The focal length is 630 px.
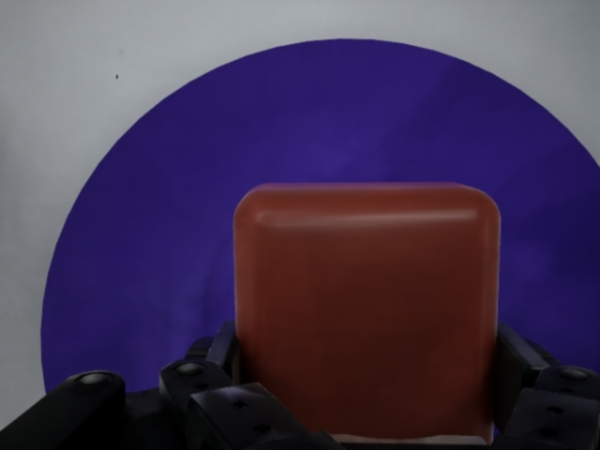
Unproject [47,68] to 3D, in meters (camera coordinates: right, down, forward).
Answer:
(-0.100, -0.062, 0.248)

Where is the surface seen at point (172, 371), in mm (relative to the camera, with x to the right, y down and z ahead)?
(-26, 29, 126)

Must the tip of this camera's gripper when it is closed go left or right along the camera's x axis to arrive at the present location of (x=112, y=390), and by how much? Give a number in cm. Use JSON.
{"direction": "left", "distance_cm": 5.2}

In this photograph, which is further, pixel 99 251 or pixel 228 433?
pixel 99 251

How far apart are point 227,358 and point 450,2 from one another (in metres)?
0.172

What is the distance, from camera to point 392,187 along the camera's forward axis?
0.153 metres

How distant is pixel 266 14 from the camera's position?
245 millimetres

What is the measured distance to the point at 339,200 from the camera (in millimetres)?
147

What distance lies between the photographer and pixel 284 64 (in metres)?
0.200

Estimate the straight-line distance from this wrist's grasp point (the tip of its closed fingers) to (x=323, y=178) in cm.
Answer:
8.7

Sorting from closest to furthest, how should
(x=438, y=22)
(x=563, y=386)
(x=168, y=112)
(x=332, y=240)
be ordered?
(x=563, y=386) → (x=332, y=240) → (x=168, y=112) → (x=438, y=22)

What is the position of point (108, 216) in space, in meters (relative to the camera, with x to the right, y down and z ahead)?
(-0.064, -0.003, 0.211)

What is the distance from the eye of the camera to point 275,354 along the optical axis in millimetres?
149

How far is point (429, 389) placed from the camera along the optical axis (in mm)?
151

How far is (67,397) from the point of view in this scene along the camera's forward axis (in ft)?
0.375

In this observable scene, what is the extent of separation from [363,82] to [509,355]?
0.104 meters

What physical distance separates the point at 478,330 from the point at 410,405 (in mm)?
24

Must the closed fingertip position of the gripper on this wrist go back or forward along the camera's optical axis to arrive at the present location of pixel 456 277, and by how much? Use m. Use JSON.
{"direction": "back", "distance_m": 0.032}

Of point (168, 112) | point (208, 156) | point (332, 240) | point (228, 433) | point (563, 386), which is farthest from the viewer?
point (208, 156)

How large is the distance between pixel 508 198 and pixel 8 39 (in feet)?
0.658

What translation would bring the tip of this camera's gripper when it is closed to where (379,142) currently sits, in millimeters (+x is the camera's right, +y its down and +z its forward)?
(12, -67, 50)

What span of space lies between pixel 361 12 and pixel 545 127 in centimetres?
8.7

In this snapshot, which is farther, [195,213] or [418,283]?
[195,213]

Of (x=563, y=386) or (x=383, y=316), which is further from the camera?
(x=383, y=316)

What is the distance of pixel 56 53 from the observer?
24.7 cm

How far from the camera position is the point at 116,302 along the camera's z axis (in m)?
0.225

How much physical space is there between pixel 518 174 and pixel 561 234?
1.01 inches
